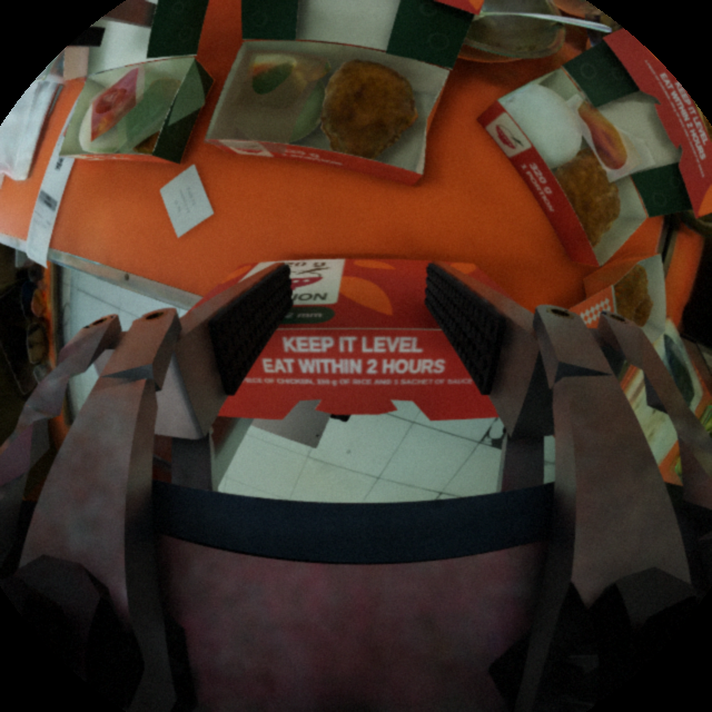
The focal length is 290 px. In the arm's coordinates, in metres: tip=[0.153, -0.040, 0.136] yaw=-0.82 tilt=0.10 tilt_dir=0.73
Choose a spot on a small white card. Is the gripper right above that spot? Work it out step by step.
Small white card: at (188, 194)
Where the gripper would land: (359, 272)
Error right in the picture ≈ -0.168 m
Error up in the picture ≈ 0.085 m
Picture right, in the arm's axes = (cos(yaw), sin(yaw)) = (cos(-0.82), sin(-0.82)) = (0.682, -0.731)
Picture up, in the arm's axes = (-sin(yaw), cos(yaw)) = (0.731, 0.682)
Move = error right × picture right + error up × picture up = -0.168 × (0.682, -0.731) + 0.085 × (0.731, 0.682) = (-0.052, 0.181) m
New position = tip + move = (0.153, -0.040) + (-0.052, 0.181) = (0.101, 0.141) m
Length of the move = √((-0.052)² + 0.181²) = 0.188 m
Lined up (within 0.02 m)? 0.188 ≥ 0.02, so no
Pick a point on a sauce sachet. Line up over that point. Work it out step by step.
Sauce sachet: at (274, 102)
Where the gripper would land: (359, 272)
Error right in the picture ≈ -0.064 m
Error up in the picture ≈ 0.144 m
Picture right, in the arm's axes = (cos(yaw), sin(yaw)) = (cos(-0.82), sin(-0.82)) = (0.682, -0.731)
Picture up, in the arm's axes = (-sin(yaw), cos(yaw)) = (0.731, 0.682)
Move = error right × picture right + error up × picture up = -0.064 × (0.682, -0.731) + 0.144 × (0.731, 0.682) = (0.062, 0.145) m
New position = tip + move = (0.153, -0.040) + (0.062, 0.145) = (0.215, 0.105) m
Length of the move = √(0.062² + 0.145²) = 0.158 m
Lined up already (within 0.02 m)? 0.158 ≥ 0.02, so no
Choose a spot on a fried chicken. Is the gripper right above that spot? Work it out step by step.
Fried chicken: at (366, 92)
Where the gripper would land: (359, 272)
Error right in the picture ≈ 0.008 m
Error up in the picture ≈ 0.146 m
Picture right, in the arm's axes = (cos(yaw), sin(yaw)) = (cos(-0.82), sin(-0.82)) = (0.682, -0.731)
Picture up, in the arm's axes = (-sin(yaw), cos(yaw)) = (0.731, 0.682)
Move = error right × picture right + error up × picture up = 0.008 × (0.682, -0.731) + 0.146 × (0.731, 0.682) = (0.112, 0.094) m
New position = tip + move = (0.153, -0.040) + (0.112, 0.094) = (0.265, 0.054) m
Length of the move = √(0.112² + 0.094²) = 0.146 m
Lined up (within 0.02 m)? 0.146 ≥ 0.02, so no
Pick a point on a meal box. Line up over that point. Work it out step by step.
Meal box: at (614, 237)
Where the gripper would land: (359, 272)
Error right in the picture ≈ 0.269 m
Error up in the picture ≈ 0.054 m
Picture right, in the arm's axes = (cos(yaw), sin(yaw)) = (cos(-0.82), sin(-0.82)) = (0.682, -0.731)
Picture up, in the arm's axes = (-sin(yaw), cos(yaw)) = (0.731, 0.682)
Move = error right × picture right + error up × picture up = 0.269 × (0.682, -0.731) + 0.054 × (0.731, 0.682) = (0.223, -0.160) m
New position = tip + move = (0.153, -0.040) + (0.223, -0.160) = (0.376, -0.200) m
Length of the move = √(0.223² + (-0.160)²) = 0.274 m
Lined up already (within 0.02 m)? 0.274 ≥ 0.02, so no
